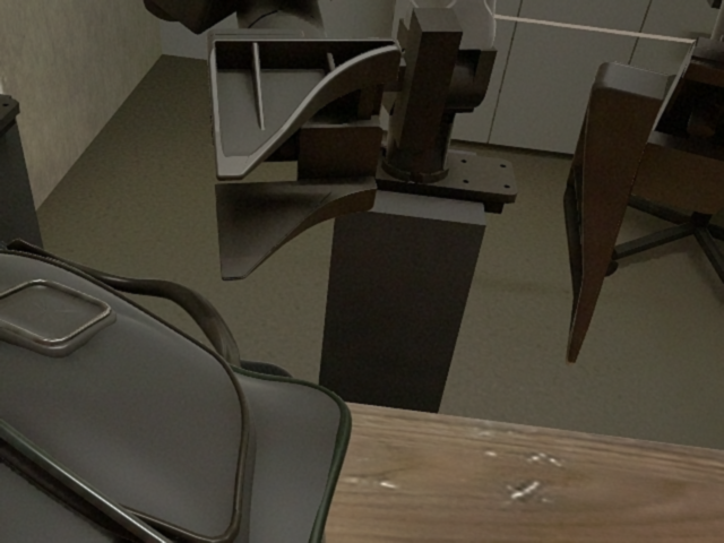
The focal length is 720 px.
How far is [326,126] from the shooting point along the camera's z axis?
0.421 metres

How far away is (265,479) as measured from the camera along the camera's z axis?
0.278 metres

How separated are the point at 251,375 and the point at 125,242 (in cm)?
175.3

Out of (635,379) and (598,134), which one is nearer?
(598,134)

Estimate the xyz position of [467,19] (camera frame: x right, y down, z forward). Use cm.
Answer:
(8.4, -20.0, 56.7)

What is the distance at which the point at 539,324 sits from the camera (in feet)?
6.230

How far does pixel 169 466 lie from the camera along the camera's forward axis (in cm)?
25.7

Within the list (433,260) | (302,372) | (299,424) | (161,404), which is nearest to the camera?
(161,404)

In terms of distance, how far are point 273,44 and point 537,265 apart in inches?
72.25

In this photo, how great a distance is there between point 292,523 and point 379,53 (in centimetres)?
23.3

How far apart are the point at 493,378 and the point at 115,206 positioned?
1205 mm

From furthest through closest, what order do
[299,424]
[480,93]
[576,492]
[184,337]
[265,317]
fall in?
[265,317] → [480,93] → [576,492] → [184,337] → [299,424]

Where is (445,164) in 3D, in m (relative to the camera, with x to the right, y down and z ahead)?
(0.080, -0.103, 0.689)

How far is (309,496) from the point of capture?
0.278 meters

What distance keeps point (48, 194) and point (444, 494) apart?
199.6 centimetres

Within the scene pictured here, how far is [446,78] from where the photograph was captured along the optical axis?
444mm

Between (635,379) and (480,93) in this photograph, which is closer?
(480,93)

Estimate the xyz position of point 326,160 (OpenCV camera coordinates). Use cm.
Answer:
(-2.2, -6.9, 44.1)

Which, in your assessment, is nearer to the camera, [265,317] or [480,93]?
[480,93]

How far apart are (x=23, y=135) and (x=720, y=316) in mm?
1985

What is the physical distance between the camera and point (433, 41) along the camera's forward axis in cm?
42.1

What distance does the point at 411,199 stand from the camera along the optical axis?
682mm

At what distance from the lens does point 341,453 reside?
11.59 inches
